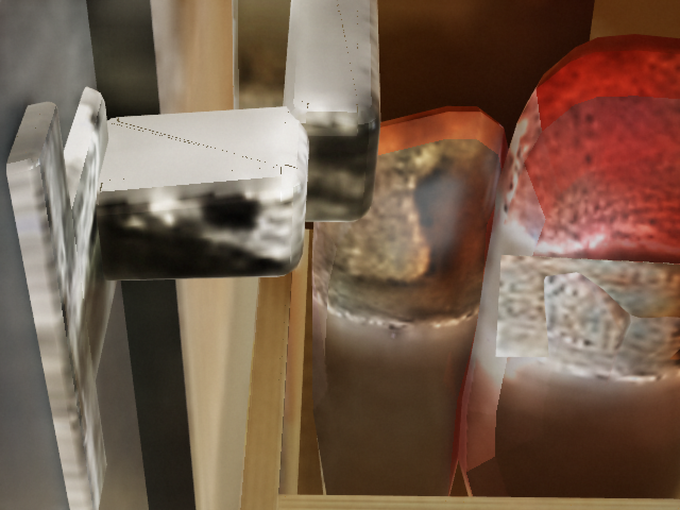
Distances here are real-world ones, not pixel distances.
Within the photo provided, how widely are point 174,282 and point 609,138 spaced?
0.392 ft

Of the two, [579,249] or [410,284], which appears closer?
[579,249]

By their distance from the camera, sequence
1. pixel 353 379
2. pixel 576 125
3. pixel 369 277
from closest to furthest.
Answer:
pixel 576 125 → pixel 369 277 → pixel 353 379

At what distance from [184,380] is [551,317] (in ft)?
0.349

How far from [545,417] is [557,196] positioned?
0.063m

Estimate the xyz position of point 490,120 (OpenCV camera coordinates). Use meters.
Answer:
(0.035, -0.032, 0.335)

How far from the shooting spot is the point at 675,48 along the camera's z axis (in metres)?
0.324

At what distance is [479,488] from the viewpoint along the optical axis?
390mm

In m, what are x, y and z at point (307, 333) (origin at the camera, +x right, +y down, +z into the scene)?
(-0.011, 0.027, 0.492)

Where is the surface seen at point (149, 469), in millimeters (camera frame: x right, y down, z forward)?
(-38, 42, 280)

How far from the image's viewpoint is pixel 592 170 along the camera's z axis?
0.321 metres

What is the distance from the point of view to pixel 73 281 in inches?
6.97

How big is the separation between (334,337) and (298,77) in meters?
0.162

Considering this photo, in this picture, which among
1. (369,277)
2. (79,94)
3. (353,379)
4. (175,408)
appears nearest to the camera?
(79,94)

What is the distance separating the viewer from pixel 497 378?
35.7 cm

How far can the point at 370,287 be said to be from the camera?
1.134 ft

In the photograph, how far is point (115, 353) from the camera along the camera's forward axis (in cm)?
22.4

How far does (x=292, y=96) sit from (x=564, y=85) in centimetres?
13.7

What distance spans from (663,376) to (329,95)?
170mm

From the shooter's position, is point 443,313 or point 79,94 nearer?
point 79,94

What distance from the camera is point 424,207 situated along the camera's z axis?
1.101 feet

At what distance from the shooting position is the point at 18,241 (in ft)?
0.535

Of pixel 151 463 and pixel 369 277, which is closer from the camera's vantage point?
pixel 151 463
